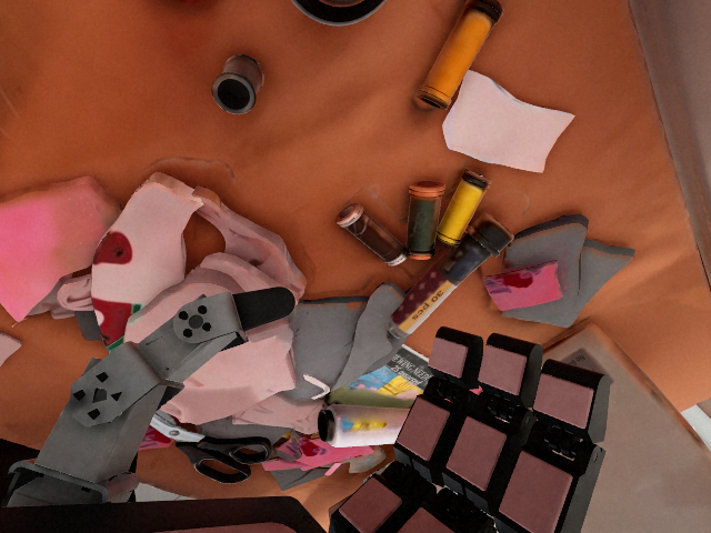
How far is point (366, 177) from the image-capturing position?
0.28m

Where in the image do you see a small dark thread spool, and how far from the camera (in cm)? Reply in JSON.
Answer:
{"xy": [229, 89], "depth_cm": 20.4}

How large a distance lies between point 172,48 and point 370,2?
13.8cm

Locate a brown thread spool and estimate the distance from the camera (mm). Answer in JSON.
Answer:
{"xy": [357, 222], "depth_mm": 275}

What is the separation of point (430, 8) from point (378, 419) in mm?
339

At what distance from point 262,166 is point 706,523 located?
381 mm

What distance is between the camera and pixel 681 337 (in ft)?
1.47

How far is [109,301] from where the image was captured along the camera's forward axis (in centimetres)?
27.2

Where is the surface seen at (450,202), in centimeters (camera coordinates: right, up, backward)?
(6.9, 4.6, -28.9)

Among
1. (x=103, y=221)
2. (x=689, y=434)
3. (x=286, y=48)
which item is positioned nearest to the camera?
(x=286, y=48)

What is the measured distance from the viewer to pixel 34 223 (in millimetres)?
245

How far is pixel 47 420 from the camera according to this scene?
0.36 metres

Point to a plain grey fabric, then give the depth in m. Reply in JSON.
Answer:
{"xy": [603, 262], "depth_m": 0.336}

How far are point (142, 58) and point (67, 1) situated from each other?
0.123 ft

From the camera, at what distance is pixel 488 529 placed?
0.20 meters

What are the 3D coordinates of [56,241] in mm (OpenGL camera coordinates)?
(-189, 16, -252)

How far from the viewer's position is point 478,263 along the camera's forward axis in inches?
11.93

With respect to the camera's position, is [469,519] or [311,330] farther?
[311,330]

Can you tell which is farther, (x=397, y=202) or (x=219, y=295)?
(x=397, y=202)

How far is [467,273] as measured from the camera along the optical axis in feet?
1.01
